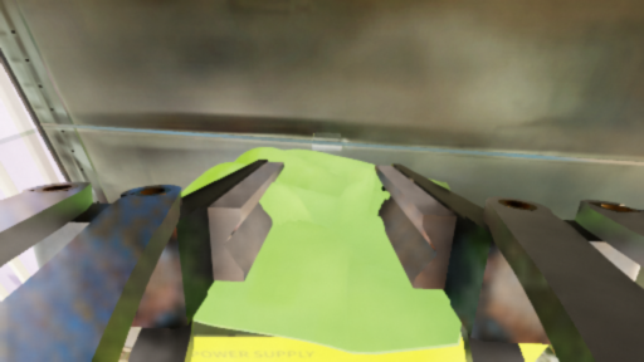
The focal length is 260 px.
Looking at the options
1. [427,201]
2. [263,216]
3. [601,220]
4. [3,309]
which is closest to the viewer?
[3,309]

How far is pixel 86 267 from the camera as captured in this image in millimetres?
25

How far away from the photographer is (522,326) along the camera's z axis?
0.049 m

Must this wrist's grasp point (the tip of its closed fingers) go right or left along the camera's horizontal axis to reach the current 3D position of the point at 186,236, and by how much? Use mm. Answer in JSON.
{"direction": "left", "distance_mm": 29}

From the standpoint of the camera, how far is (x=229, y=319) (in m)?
0.091

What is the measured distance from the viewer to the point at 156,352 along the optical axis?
46mm

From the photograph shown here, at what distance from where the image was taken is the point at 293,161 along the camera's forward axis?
0.141 m

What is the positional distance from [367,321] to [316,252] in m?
0.027

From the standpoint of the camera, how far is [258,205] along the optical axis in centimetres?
9.0

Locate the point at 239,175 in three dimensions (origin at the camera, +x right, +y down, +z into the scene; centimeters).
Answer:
(-2.8, -0.2, 8.6)

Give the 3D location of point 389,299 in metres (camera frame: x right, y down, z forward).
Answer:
(0.020, 0.036, 0.077)

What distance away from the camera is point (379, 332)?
7.8cm

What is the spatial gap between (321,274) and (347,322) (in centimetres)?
1.7

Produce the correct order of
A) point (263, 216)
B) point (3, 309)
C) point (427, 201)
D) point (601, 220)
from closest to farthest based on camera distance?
point (3, 309)
point (601, 220)
point (427, 201)
point (263, 216)

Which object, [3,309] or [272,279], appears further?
[272,279]

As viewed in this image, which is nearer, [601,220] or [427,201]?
[601,220]

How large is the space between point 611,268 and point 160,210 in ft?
0.190

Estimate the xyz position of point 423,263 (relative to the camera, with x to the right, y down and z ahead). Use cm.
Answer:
(2.5, 2.0, 6.3)

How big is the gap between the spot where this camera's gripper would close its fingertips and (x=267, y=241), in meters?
0.042

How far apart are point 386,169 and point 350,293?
52mm

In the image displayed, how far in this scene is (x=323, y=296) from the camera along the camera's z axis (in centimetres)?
8.5

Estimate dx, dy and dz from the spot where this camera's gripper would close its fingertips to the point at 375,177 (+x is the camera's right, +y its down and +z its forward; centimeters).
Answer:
(1.9, -0.2, -1.5)

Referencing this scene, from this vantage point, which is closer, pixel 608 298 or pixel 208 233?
pixel 608 298

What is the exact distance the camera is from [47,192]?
0.046 m

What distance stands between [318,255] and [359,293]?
0.058 feet

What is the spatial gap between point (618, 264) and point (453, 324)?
0.129 feet
